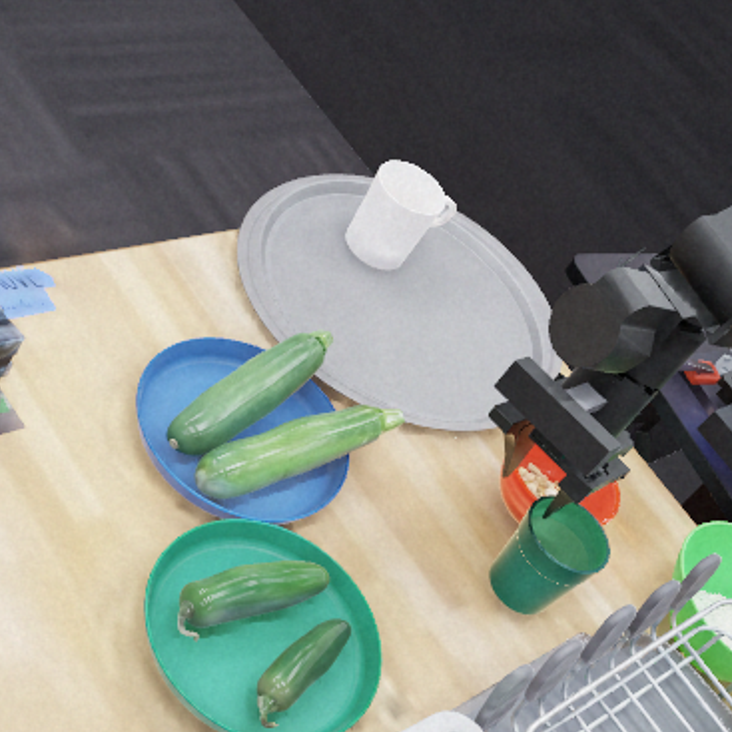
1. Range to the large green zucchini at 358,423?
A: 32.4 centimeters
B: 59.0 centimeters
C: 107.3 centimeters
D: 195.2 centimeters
C
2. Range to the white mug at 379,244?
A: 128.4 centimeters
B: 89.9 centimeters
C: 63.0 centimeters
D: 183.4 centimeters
A
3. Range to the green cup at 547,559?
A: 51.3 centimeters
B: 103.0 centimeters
B
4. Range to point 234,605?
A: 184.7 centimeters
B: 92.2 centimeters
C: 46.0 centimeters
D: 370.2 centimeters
B
